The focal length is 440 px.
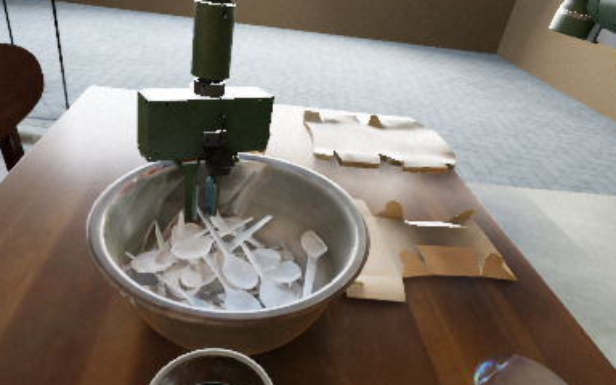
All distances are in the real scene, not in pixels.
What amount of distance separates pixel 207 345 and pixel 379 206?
444 mm

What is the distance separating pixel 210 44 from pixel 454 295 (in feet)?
1.494

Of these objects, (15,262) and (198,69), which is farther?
(15,262)

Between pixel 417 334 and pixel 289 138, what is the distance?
1.746ft

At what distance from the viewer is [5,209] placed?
23.83 inches

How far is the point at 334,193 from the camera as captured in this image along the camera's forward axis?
0.559 metres

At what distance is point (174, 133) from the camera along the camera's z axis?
18.50 inches

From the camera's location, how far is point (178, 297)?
460mm

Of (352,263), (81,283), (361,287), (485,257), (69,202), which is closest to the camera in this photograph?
(352,263)

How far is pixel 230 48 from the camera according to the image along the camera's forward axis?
467 millimetres

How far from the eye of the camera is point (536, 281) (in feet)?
2.217

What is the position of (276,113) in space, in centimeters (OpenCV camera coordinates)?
(-7.9, -19.7, 107.1)

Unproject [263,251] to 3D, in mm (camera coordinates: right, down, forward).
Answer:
(-57, 74, 553)

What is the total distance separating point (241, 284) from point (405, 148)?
60.0 cm

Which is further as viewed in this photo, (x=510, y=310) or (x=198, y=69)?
(x=510, y=310)

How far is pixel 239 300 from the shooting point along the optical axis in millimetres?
467

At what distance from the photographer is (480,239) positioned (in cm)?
73.0
